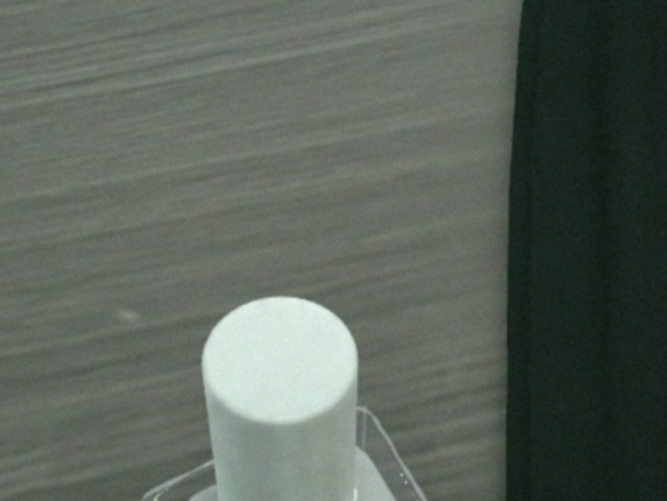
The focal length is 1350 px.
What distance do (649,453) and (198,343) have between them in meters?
0.072

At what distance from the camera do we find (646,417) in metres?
0.199

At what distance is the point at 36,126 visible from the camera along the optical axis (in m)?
0.246

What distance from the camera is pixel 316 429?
0.441ft

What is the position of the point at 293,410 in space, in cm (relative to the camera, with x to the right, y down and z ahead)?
(-0.4, 1.6, 13.2)

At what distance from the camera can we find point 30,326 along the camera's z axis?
21.7 cm

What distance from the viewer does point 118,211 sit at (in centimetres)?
23.3

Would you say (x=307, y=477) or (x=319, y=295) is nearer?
(x=307, y=477)

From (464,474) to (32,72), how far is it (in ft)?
0.379

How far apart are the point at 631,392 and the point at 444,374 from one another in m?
0.029

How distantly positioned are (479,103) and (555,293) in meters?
0.048

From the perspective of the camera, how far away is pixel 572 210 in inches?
8.99

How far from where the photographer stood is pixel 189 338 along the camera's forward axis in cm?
21.6

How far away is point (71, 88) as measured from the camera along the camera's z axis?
0.253 metres

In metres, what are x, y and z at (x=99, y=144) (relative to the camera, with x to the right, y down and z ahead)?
(-0.042, -0.019, 0.243)

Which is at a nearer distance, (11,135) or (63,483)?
(63,483)

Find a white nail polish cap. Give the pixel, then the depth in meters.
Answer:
(265, 380), 0.135 meters

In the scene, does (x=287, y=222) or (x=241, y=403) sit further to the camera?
(x=287, y=222)
